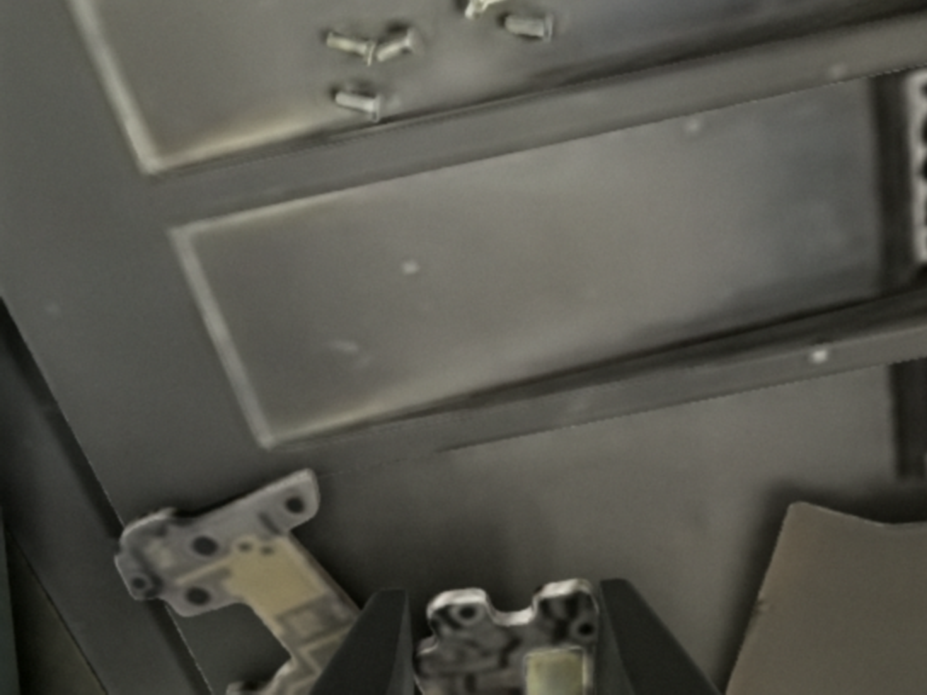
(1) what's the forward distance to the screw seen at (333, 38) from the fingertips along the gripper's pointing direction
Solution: ~0.006 metres
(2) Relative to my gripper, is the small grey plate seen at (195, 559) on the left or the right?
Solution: left
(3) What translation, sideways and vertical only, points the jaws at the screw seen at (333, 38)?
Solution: 0.012 metres left and 0.059 metres up
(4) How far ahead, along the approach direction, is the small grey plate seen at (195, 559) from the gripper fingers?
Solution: ~0.005 metres
